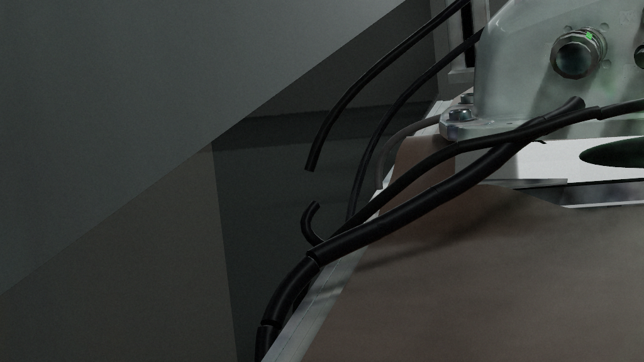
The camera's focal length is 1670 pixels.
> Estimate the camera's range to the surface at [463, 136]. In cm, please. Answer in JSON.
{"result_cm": 94.7}
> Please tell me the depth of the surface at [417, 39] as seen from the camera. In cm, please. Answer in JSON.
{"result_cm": 98.2}
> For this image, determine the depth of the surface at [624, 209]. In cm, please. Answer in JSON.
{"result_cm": 89.3}
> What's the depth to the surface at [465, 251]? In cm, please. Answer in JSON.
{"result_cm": 83.2}
